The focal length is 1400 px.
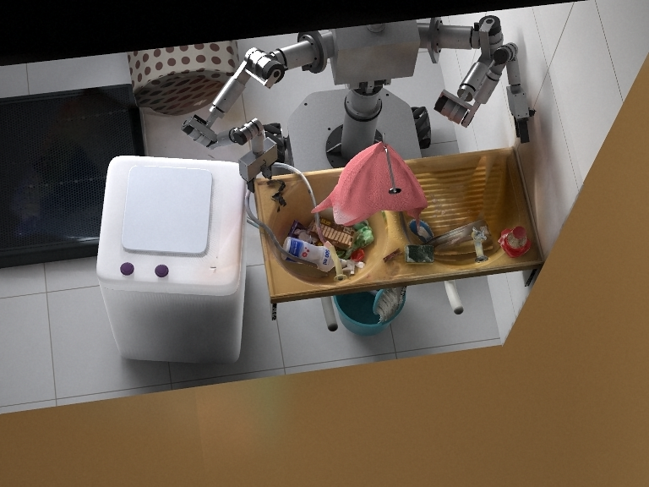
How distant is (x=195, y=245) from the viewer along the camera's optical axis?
4902 mm

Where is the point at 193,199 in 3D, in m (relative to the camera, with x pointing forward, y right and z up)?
(4.971, -0.463, 0.157)

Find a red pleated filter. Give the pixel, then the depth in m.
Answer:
[515, 246], 4.940 m

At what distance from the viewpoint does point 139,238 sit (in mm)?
4903

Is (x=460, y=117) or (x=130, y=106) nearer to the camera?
(x=460, y=117)

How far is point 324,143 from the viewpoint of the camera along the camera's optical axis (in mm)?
5724

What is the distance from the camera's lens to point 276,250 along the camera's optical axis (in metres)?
5.036

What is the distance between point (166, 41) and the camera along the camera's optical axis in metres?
3.204

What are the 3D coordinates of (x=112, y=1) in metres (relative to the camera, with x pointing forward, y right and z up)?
(3.156, -0.477, 0.545)

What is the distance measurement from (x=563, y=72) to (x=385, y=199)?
695mm

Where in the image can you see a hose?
[270, 232]

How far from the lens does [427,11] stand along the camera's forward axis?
3266 mm

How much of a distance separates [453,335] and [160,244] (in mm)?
1454

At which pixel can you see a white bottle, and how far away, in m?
(309, 249), 5.020 m

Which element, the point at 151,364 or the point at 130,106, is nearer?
the point at 151,364

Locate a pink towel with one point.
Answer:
(360, 199)

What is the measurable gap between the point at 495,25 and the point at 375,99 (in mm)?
630

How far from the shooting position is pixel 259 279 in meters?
5.825

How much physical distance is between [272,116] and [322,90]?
0.845 feet

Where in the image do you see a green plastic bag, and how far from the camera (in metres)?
(361, 232), 5.102 metres

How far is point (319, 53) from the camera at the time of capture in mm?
4853

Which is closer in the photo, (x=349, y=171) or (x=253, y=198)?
(x=349, y=171)
